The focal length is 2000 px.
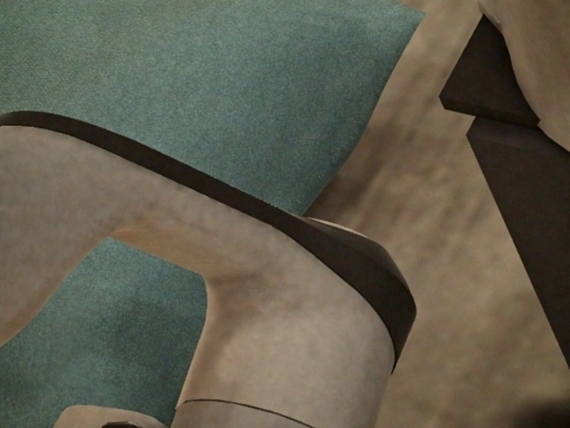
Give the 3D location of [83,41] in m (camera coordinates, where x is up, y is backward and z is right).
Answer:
(0.113, -1.311, -0.133)

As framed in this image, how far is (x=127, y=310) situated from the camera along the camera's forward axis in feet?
4.059

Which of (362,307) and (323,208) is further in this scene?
(323,208)

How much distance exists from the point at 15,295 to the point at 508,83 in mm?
222

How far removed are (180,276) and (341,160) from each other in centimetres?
14.8

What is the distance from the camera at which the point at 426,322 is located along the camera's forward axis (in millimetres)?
1304

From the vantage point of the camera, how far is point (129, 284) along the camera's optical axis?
4.076 feet

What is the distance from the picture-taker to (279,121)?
129.6 cm

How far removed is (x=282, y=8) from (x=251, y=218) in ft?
1.312

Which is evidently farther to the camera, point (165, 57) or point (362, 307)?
point (165, 57)

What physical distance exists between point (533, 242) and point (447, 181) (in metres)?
0.471

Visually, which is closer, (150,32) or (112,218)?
(112,218)

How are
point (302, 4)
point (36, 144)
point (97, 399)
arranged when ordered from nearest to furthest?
point (36, 144)
point (97, 399)
point (302, 4)

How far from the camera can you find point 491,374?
1.266m

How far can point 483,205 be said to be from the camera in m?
1.341

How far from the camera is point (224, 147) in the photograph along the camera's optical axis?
1275mm

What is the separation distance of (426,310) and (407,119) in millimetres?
160

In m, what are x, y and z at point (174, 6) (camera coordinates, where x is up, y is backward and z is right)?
(0.138, -1.326, -0.074)

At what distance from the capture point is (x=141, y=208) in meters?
0.884

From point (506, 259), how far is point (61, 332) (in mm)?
297

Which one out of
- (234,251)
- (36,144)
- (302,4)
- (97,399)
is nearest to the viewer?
(36,144)

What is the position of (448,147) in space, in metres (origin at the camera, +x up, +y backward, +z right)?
(0.046, -1.377, 0.113)

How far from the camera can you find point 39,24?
1333mm
